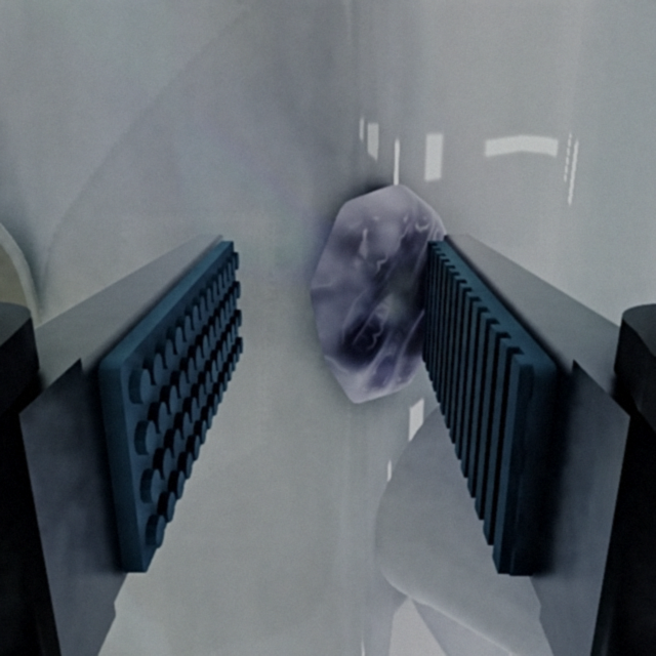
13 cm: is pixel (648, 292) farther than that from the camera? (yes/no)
yes
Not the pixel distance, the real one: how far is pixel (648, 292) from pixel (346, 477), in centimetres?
9.6 cm
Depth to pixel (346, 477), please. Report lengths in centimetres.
13.1 cm
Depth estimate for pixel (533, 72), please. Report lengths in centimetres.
13.1 cm
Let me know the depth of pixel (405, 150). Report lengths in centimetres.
11.0 cm
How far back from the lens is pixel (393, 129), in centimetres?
10.7 cm
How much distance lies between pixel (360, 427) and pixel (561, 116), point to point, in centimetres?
8.6 cm
